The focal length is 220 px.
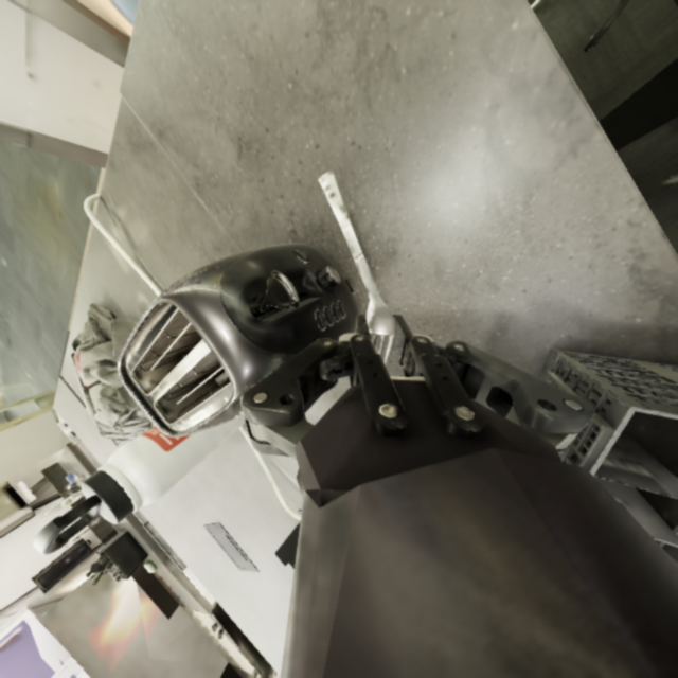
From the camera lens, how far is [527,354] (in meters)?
0.250

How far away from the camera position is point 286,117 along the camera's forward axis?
0.261 metres

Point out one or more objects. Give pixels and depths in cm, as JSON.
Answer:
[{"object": "silver fork", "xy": [381, 318], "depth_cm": 15.9}]

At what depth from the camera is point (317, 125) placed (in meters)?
0.252

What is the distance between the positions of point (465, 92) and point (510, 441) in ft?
0.962

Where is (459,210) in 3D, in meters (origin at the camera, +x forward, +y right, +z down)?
(0.229, 0.125, -0.134)

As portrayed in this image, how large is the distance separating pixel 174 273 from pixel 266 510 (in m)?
0.632

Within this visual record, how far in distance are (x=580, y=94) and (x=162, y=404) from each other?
1.623ft

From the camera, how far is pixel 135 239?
1.443ft

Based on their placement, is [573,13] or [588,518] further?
[573,13]

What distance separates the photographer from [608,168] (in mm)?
184

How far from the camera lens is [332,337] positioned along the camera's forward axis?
0.773ft

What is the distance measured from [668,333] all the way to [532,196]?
177mm

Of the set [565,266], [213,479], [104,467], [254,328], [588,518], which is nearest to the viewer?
[588,518]

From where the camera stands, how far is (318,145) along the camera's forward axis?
10.16 inches

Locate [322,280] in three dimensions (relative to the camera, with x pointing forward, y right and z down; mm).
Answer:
(234, -17, -63)

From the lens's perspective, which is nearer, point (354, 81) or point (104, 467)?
point (354, 81)

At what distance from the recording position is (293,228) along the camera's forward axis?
11.93 inches
